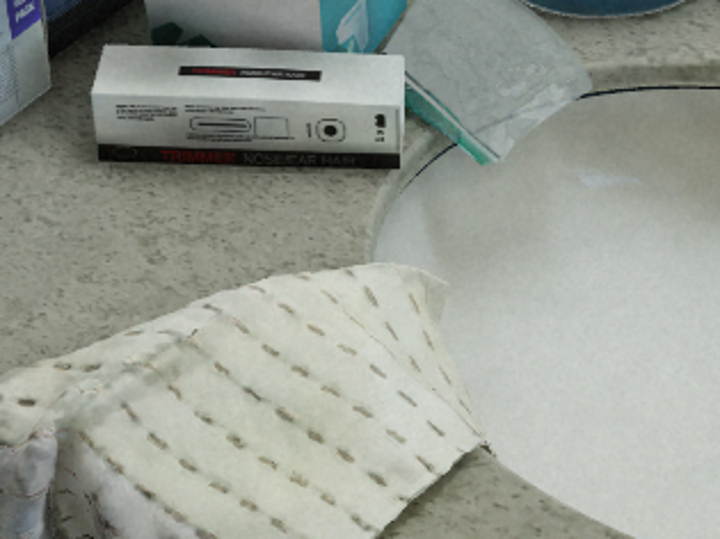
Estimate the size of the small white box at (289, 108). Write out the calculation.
Physical size ≈ 15.6 cm
Edges: (91, 103), (404, 111)
Size in pixels = √((404 − 91)² + (111 − 103)²) = 313 px
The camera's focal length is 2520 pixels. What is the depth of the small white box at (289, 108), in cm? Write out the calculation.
Depth = focal length × physical size ÷ size in pixels = 2520 × 15.6 ÷ 313 = 125.6 cm
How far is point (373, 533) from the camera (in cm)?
108.4
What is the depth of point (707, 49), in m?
1.352
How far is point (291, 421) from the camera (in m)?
1.119
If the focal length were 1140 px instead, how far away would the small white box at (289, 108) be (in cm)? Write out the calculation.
Depth = focal length × physical size ÷ size in pixels = 1140 × 15.6 ÷ 313 = 56.8 cm
